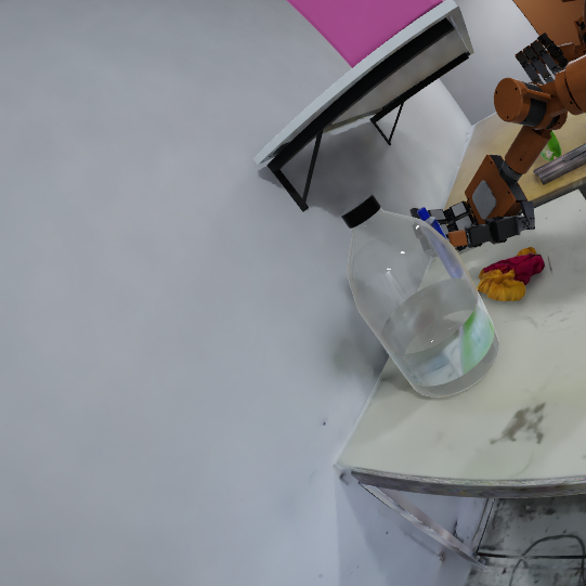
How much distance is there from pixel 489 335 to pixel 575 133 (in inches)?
38.10

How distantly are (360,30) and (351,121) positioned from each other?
44.5 cm

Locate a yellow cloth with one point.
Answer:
(516, 290)

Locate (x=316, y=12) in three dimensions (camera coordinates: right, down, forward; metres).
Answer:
(0.029, -0.361, 0.283)

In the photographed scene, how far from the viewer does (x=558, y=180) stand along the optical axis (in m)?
0.557

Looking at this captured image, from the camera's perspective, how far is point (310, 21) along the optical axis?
299 mm

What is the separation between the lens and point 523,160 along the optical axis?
0.377m

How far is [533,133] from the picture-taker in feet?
1.078

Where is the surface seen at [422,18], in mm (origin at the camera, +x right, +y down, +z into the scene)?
(142, -298, 223)

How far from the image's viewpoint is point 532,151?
352 mm

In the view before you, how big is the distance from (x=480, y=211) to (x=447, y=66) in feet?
1.608

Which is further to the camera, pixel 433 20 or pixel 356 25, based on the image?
pixel 356 25

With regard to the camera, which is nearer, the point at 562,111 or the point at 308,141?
the point at 562,111

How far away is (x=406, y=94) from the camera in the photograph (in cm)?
75.5

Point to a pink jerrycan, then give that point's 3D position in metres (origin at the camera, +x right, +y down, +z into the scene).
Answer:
[366, 13], at (0.087, -0.330, 0.254)

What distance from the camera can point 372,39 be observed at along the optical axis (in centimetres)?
27.7

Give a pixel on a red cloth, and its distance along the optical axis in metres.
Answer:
(535, 267), 0.425 metres

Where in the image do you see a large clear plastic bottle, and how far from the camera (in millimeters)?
(392, 268), 330 millimeters

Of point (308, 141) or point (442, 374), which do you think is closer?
point (442, 374)

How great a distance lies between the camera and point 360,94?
1.187 feet

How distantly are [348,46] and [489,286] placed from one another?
460mm
